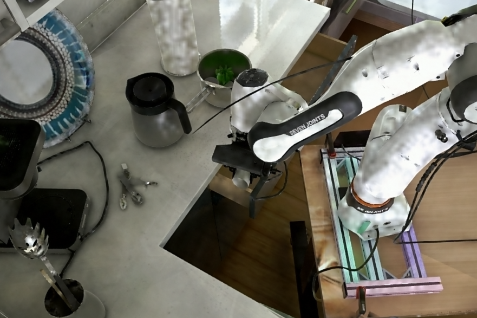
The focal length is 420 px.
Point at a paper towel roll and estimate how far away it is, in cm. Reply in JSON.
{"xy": [172, 48], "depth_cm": 131.3}
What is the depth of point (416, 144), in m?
0.885
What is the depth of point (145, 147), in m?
1.263
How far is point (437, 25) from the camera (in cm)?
67.7
